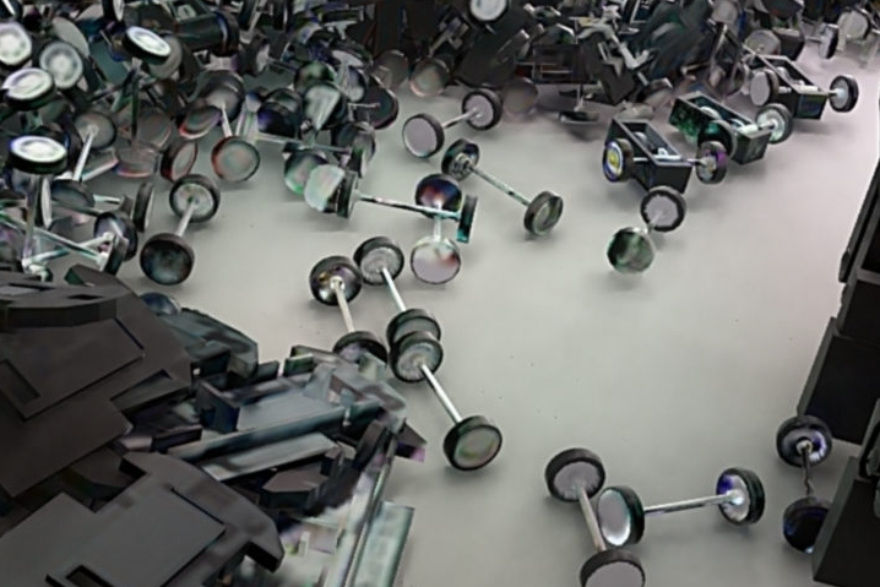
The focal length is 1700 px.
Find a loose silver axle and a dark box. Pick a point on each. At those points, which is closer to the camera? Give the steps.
Loose silver axle: at (608, 574), depth ≈ 26.8 cm
Dark box: at (766, 85), depth ≈ 45.6 cm
Compare the depths: 26.8 < 45.6
Closer to the camera: loose silver axle
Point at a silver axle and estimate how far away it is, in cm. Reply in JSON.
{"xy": [163, 266], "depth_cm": 32.3}
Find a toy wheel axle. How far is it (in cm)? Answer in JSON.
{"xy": [796, 438], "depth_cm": 31.7}
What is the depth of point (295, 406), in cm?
28.7
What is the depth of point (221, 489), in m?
0.250
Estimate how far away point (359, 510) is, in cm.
27.2
